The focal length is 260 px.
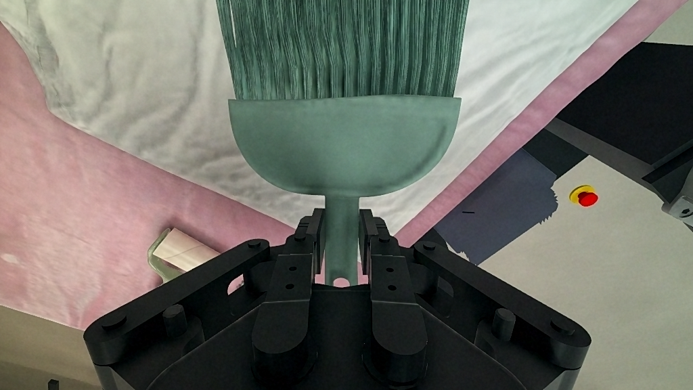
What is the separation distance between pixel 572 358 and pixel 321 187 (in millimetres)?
114

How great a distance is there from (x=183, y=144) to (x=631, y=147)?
1.847 ft

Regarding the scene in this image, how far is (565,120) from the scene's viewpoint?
43.7cm

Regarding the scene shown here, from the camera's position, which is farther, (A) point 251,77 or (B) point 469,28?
(B) point 469,28

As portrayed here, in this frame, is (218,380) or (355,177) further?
(355,177)

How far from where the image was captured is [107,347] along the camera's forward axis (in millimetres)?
63

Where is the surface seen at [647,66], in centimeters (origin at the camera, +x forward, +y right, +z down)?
(36.8, 42.6, -18.1)

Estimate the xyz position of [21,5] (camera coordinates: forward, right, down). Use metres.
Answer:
(0.242, -0.301, -0.176)

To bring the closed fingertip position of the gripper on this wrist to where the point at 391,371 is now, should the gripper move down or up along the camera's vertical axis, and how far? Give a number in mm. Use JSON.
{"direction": "down", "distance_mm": 17}

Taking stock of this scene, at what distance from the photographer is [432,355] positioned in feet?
0.202

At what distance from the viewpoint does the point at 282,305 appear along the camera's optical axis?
6.5 centimetres

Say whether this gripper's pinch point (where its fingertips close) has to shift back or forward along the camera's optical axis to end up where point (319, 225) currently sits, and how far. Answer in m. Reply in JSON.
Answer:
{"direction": "back", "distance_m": 0.023}

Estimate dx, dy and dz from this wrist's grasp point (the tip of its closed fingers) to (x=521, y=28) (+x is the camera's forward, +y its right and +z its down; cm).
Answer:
(8.1, 16.0, -16.9)

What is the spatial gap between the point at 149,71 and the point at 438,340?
0.351 meters

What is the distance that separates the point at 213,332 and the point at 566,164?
115.9cm

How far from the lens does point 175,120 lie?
0.980 ft

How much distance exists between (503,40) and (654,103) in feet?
0.896

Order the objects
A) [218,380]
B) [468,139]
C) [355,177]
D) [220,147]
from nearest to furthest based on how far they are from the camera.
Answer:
[218,380] → [355,177] → [468,139] → [220,147]

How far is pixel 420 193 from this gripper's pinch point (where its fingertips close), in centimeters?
20.9

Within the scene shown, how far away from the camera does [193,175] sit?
0.337 m

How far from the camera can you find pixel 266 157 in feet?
0.452

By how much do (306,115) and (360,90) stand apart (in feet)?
0.099

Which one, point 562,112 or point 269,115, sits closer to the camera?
point 269,115

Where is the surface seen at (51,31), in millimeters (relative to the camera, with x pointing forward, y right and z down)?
(258, -292, -162)

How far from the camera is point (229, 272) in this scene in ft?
0.298

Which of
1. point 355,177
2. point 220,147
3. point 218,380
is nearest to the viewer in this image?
point 218,380

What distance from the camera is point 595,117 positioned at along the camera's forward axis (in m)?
0.395
